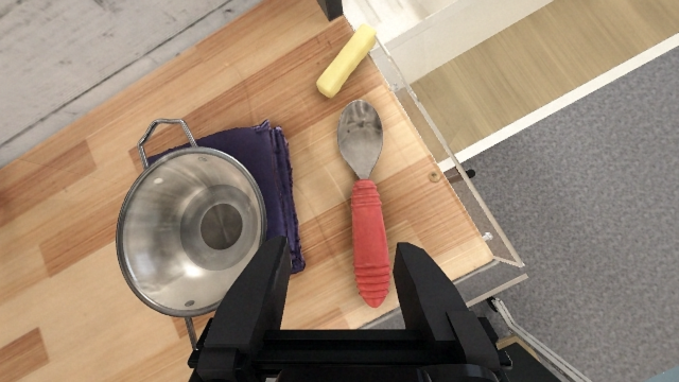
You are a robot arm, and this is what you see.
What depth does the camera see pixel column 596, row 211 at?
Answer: Around 66.8cm.
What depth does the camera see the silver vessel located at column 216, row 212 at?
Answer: Around 16.0cm.
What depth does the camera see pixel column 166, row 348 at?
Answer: Around 16.6cm.
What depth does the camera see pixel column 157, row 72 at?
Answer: Around 18.6cm.
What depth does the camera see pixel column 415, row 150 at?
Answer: Around 15.6cm.
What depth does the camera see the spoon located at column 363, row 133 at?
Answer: Around 15.9cm.
